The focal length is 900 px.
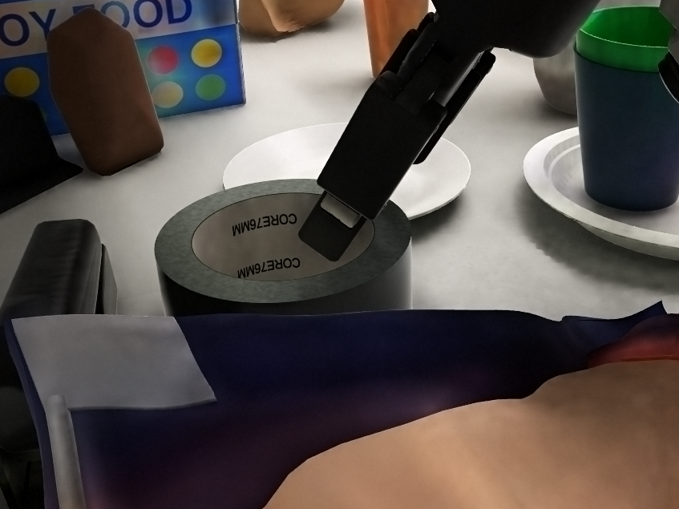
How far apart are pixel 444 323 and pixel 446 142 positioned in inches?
12.07

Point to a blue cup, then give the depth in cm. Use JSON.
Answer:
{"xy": [623, 104], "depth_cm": 45.0}

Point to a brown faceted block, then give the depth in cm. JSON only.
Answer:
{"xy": [99, 85], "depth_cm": 54.3}

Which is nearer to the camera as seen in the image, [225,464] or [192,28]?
[225,464]

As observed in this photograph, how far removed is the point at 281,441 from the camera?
21.9 centimetres

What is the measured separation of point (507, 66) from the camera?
71.4 cm

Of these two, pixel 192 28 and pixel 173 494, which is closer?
pixel 173 494

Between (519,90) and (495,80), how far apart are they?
0.090ft

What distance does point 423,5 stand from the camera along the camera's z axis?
0.66m

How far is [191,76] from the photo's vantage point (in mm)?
642

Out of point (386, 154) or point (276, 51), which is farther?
point (276, 51)

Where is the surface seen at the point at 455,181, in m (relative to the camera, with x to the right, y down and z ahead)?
(0.065, -0.041, 0.505)

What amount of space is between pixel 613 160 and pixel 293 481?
332 millimetres

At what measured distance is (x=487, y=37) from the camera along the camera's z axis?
12.59 inches

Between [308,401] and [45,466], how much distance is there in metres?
0.07

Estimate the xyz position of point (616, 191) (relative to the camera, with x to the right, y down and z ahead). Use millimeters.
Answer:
(149, -34, 483)

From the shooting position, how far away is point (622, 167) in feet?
1.55

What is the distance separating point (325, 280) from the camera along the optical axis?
13.75 inches

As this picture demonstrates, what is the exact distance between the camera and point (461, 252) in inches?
18.22
